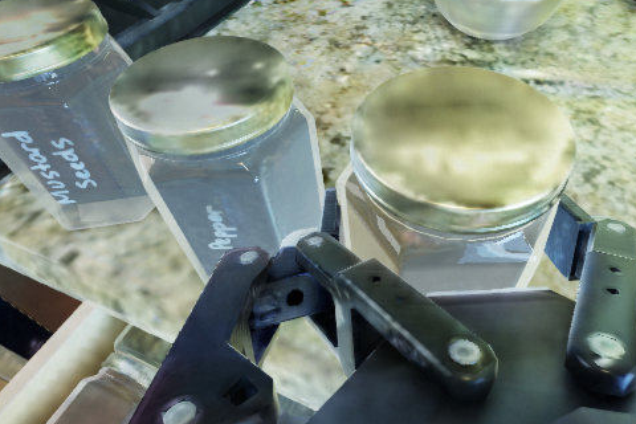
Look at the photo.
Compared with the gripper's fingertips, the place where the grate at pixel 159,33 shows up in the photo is higher.
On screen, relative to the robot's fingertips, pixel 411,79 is higher.
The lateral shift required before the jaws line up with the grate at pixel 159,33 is 19cm to the left.
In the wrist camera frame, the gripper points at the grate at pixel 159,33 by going up.
